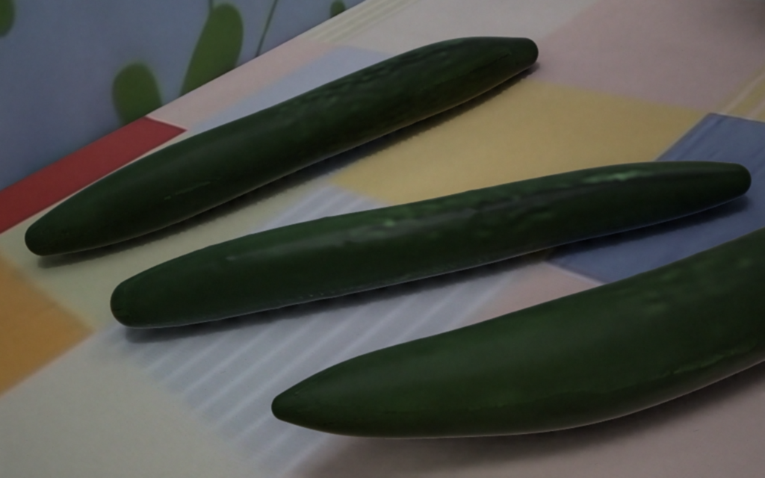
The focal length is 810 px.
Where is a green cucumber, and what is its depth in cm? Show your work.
Location: (524, 368)
Edge pixels: (515, 310), (553, 430)
Size in pixels = √((553 - 515)² + (430 - 310)²) = 126 px
True size ≈ 3.9 cm
Distance from the camera = focal length × true size / size in pixels = 810 × 3.9 / 126 = 25.1 cm
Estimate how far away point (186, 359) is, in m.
0.340
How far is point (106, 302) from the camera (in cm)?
38.8
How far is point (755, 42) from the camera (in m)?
0.465
